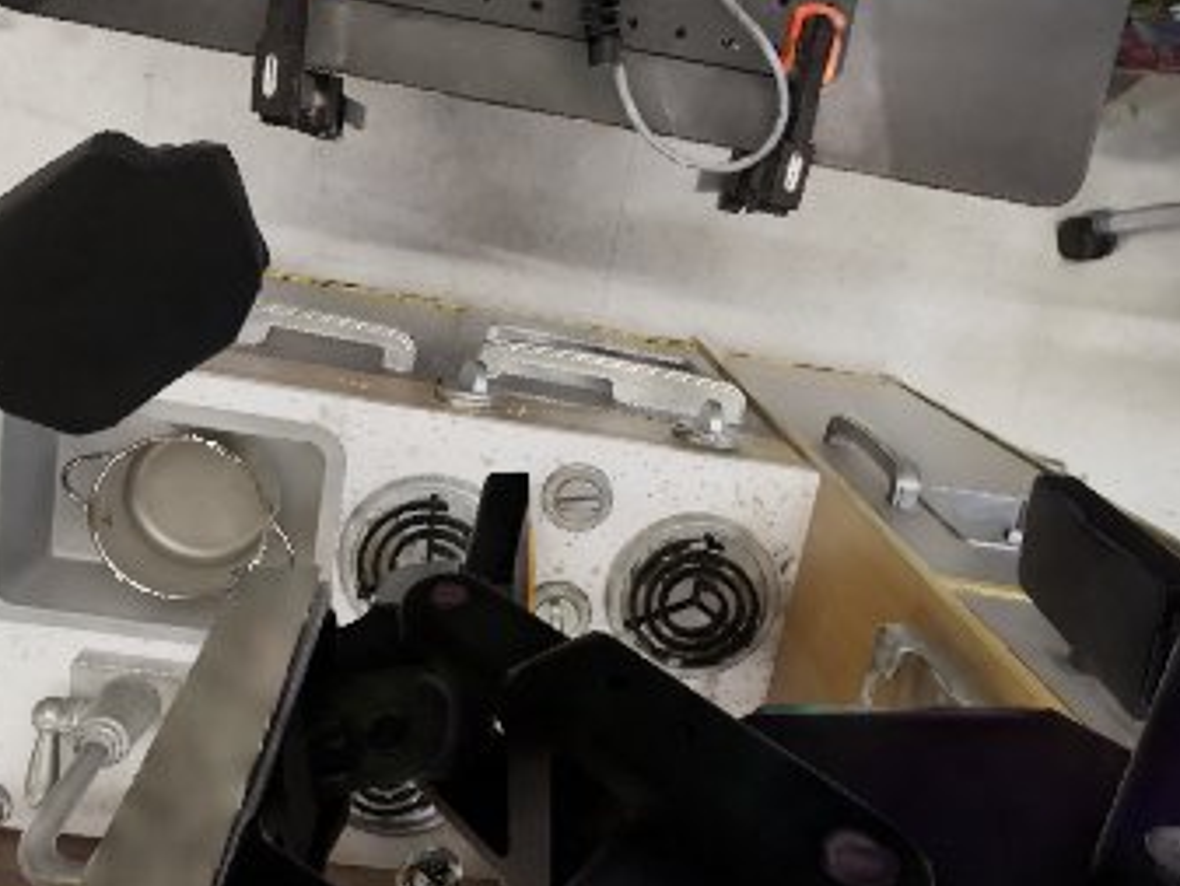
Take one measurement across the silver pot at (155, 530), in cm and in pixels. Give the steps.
Actual span ≈ 13.3 cm
Edge pixels: (155, 434), (205, 598)
Span in the image = √((205 - 155)² + (598 - 434)²) = 171 px
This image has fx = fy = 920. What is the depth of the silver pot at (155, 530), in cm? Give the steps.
Depth = focal length × actual span / span in the image = 920 × 13.3 / 171 = 71.6 cm
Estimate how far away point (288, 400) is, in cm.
65.7
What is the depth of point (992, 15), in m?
0.497
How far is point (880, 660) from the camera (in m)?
0.481
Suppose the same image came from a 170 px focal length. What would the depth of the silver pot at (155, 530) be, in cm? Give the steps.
Depth = focal length × actual span / span in the image = 170 × 13.3 / 171 = 13.2 cm
